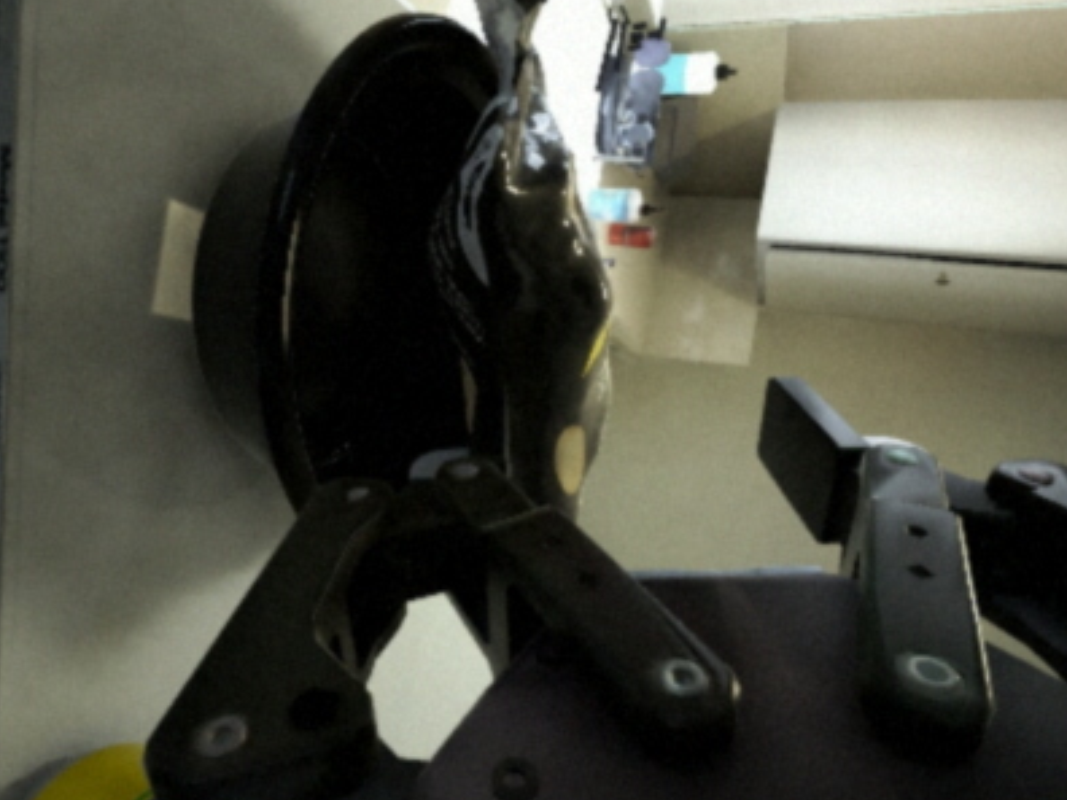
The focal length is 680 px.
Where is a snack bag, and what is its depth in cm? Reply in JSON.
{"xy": [553, 319], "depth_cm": 16.3}
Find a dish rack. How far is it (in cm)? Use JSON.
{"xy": [634, 127], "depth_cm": 147.3}
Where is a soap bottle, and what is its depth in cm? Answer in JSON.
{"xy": [626, 206], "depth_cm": 150.0}
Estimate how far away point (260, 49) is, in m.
0.210
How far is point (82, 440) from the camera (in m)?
0.177
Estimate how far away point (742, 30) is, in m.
1.470
